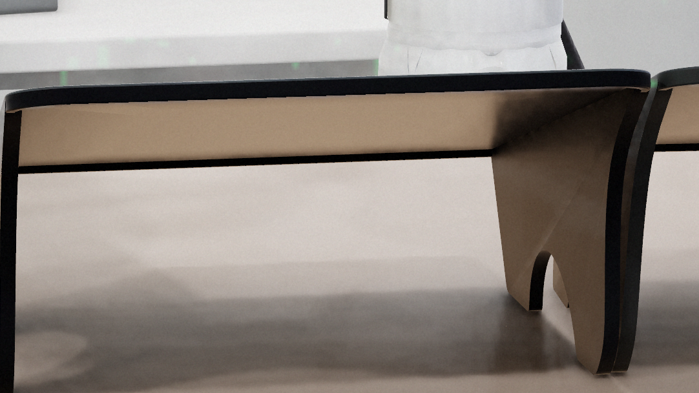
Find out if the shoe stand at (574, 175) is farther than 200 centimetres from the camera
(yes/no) no
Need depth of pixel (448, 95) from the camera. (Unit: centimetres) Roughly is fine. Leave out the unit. 92
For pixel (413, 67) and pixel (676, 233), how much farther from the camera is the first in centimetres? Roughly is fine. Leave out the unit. 46
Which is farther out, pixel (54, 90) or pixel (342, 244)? pixel (342, 244)
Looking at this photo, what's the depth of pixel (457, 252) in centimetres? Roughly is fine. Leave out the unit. 122
